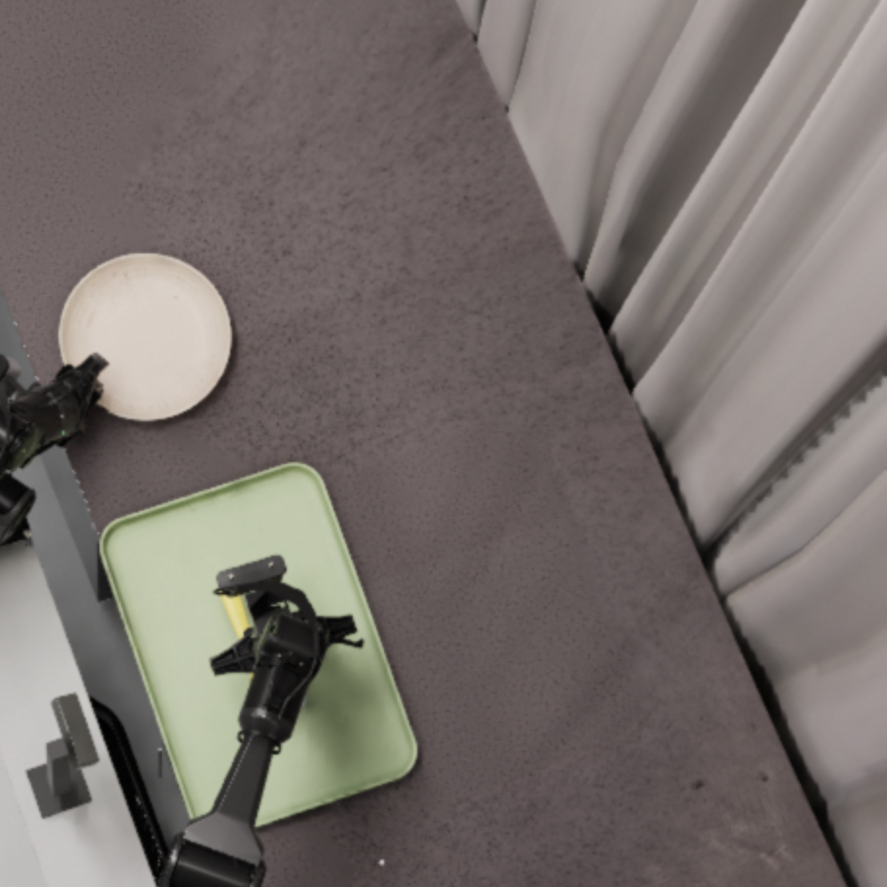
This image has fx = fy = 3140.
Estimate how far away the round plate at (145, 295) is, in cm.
364.2
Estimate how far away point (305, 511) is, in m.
3.535
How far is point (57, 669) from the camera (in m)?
3.589
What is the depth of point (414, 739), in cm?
345.5
